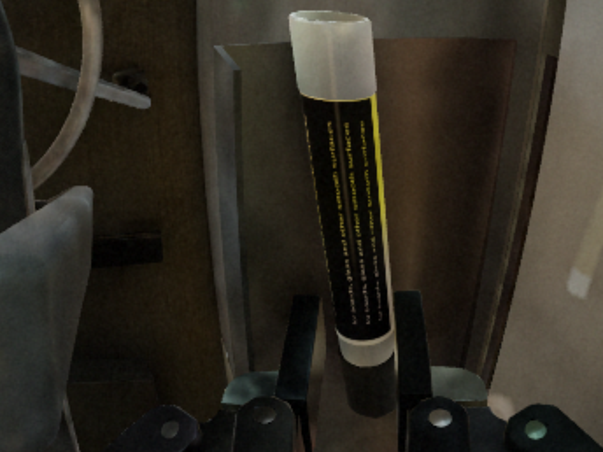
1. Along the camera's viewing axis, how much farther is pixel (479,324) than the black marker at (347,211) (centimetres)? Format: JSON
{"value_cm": 5.2}
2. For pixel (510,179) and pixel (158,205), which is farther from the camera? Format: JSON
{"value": "pixel (158,205)"}
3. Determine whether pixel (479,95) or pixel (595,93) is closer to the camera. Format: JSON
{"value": "pixel (595,93)"}
